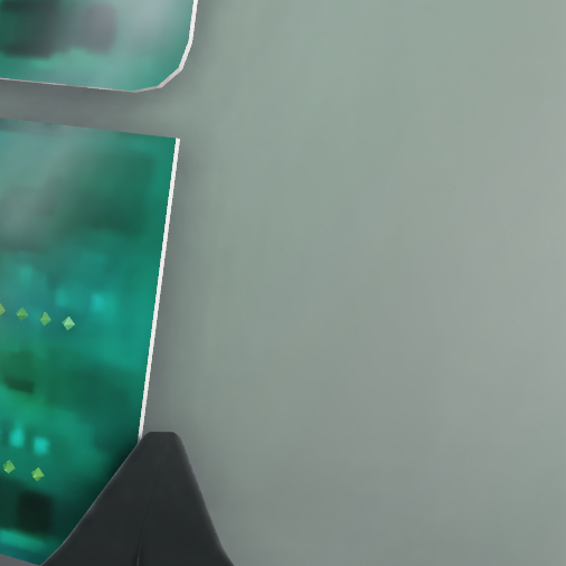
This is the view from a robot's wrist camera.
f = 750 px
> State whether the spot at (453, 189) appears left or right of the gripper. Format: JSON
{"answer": "right"}
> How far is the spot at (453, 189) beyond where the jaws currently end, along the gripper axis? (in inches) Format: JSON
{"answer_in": 0.4}
